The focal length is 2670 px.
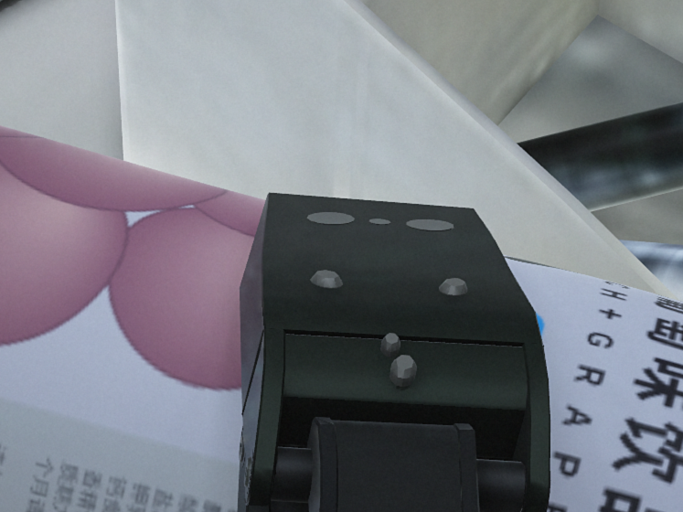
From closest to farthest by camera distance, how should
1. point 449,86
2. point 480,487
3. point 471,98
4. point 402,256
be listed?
point 480,487 < point 402,256 < point 449,86 < point 471,98

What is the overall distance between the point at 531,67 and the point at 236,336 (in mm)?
287

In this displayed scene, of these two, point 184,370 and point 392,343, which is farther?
point 184,370

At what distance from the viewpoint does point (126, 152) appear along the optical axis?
0.587 metres

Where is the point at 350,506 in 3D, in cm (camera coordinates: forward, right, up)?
(27.8, 0.1, -2.6)

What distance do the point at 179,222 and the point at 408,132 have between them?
17.9 cm

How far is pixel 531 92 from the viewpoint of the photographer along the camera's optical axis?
61.0 centimetres

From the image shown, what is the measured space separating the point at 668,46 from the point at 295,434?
33.9 cm

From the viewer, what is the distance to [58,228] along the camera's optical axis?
0.334m

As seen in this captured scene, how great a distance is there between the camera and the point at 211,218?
0.341 m

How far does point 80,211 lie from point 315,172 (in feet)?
0.686

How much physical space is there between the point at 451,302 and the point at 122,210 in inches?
2.12

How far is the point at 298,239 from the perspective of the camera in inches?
12.65

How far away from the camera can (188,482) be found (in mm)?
323

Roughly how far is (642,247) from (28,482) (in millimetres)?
220

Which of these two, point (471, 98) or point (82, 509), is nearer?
point (82, 509)

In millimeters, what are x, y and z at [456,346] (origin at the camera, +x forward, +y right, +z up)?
(299, 13, -10)

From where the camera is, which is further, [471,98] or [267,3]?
[471,98]

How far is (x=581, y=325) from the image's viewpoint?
33.2 cm

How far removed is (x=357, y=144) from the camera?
52.7 centimetres

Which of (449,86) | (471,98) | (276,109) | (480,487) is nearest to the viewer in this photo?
(480,487)

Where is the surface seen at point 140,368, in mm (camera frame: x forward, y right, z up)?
(325, -24, -14)

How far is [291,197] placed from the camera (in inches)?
13.28
